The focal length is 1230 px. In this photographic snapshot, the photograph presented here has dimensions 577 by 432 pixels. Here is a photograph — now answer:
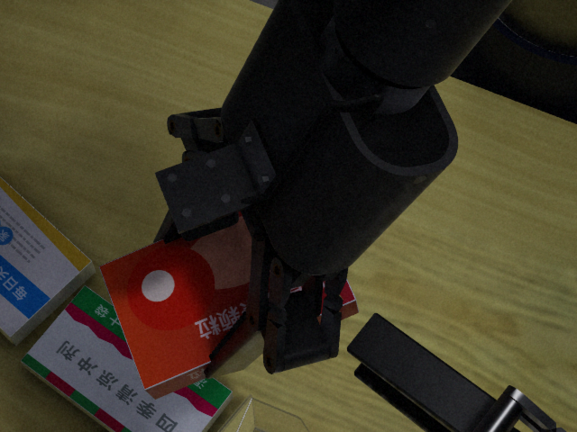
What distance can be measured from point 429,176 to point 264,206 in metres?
0.080

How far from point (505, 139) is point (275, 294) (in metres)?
0.487

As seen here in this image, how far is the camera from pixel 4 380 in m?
0.863

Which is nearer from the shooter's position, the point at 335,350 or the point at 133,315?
the point at 335,350

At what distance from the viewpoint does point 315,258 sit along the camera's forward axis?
47.1 cm

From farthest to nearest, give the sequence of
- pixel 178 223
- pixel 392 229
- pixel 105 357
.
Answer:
pixel 392 229
pixel 105 357
pixel 178 223

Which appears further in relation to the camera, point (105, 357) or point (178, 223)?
point (105, 357)

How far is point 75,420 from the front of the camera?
852 mm

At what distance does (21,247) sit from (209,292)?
1.101 feet

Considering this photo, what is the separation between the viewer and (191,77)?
0.964 m

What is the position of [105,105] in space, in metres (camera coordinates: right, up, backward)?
(-0.142, 0.085, -0.953)

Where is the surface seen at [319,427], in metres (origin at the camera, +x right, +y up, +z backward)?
(0.021, -0.146, -0.852)

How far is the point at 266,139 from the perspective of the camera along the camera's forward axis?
18.54 inches

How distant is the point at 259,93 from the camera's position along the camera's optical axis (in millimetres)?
469

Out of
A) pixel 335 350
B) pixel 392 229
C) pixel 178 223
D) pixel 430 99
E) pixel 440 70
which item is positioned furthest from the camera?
pixel 392 229

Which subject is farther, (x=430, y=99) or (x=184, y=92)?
(x=184, y=92)

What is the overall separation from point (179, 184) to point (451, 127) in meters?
0.109

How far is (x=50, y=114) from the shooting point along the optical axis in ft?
3.114

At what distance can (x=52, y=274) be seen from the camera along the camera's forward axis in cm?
87.3

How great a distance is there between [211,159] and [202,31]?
20.37 inches

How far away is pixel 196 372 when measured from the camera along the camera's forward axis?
0.577m

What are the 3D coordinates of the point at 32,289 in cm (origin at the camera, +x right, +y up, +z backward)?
(-18.1, -5.2, -86.8)
